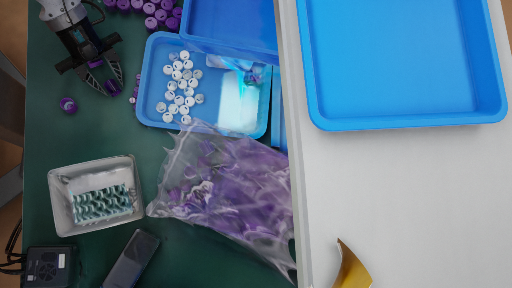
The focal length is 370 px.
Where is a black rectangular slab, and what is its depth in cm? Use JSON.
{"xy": [129, 261], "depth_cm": 73.8}
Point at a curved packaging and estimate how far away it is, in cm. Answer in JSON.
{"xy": [356, 270], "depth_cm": 38.8}
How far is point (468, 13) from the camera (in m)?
0.498
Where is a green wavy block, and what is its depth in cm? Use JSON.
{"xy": [91, 203], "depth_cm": 77.1}
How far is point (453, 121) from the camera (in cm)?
44.5
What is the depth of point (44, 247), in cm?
71.4
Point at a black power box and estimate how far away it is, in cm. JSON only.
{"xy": [60, 267], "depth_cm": 71.3}
